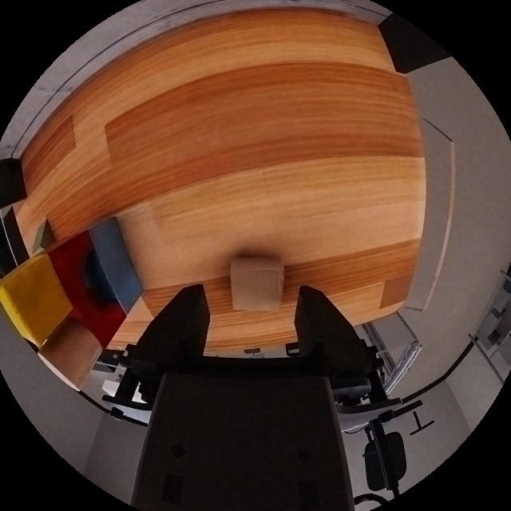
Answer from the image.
I'm curious how wide the plain wooden block seen at x=263, y=285 is. (Unit: inches) Leave out the unit. -> 1.2
Which one is more in the foreground, the plain wooden block seen at x=263, y=285 or the red arch seen at x=64, y=251? -> red arch
Next, the distance between the red arch seen at x=64, y=251 and the plain wooden block seen at x=263, y=285. (Unit: inches) Leave out the unit. -> 4.2
